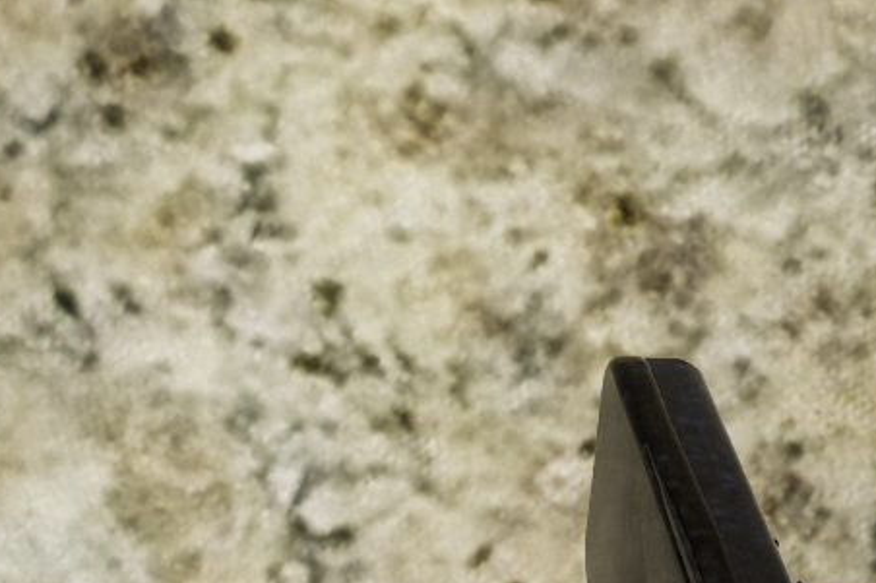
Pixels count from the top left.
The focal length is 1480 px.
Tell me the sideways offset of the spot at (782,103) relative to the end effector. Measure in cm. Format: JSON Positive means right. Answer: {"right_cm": 9.9}
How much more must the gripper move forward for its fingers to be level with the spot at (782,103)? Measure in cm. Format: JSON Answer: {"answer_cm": 13.4}
